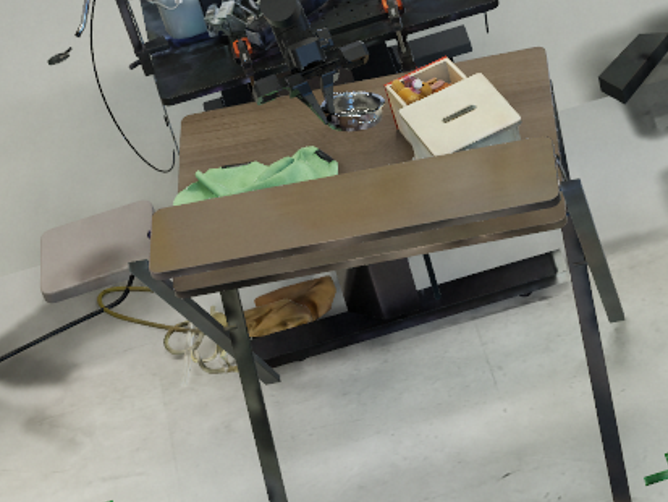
The real-world distance between the silver metal pot at (350, 109) and the point at (426, 334) is approximately 91cm.
The segment joining the point at (212, 497) and the point at (105, 190) has a length of 98cm.
The point at (135, 174) lies at a distance from the point at (574, 327) of about 113cm.
Depth-wise, the point at (212, 497) exceeds the silver metal pot at (350, 109) by 62cm.
The 3D distance between the point at (359, 225) and the point at (435, 404) comes to 95cm.
The depth of the point at (135, 174) is 533cm.
The range from the camera to the point at (435, 404) is 463cm.
